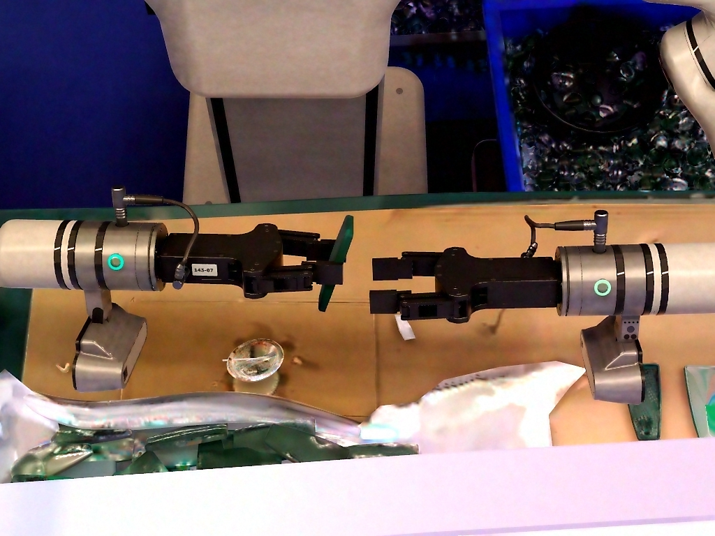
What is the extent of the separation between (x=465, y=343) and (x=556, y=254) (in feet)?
0.854

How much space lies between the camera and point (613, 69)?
161.0cm

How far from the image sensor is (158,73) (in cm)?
221.2

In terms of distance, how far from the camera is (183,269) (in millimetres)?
864

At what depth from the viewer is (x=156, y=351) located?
44.16 inches

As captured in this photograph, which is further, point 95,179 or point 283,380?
point 95,179

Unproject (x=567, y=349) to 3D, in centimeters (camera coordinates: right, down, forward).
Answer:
(21.5, 8.3, 113.1)

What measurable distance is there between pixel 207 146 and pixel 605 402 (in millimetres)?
913

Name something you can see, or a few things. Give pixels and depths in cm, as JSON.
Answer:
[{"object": "small clear round container", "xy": [262, 363], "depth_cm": 111.1}, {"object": "dark green rectangular slab", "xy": [338, 250], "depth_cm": 87.7}, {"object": "black bowl", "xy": [570, 38], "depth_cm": 160.0}]

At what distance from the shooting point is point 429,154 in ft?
7.011

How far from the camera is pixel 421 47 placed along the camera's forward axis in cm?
191.4

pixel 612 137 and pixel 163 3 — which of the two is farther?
pixel 612 137

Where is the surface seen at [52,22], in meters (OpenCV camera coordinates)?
(-0.624, -0.502, 2.263)

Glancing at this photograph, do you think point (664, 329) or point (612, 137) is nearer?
point (664, 329)

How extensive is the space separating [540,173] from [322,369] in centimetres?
55.2

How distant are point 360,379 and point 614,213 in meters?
0.336

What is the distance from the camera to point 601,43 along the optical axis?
1.608m

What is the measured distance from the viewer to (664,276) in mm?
855
